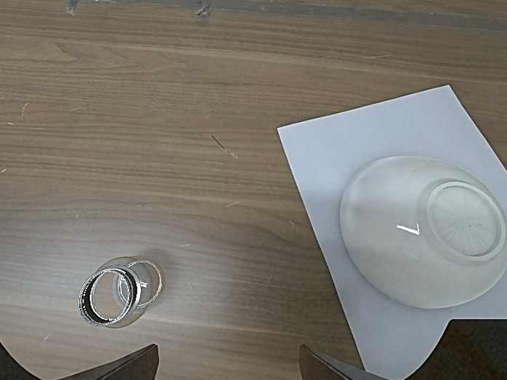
For alignment with the surface at (506, 139), the direction of travel is right.
In the gripper's frame, the white bowl @ (444, 224)'s up/down displacement from the approach line is 24 millimeters up.
Pointing the fingers straight at the surface at (238, 64) calls for a shift of 8 millimeters right and 146 millimeters up.
The clear bottle @ (132, 301) sits 79 millimeters from the gripper's fingertips.
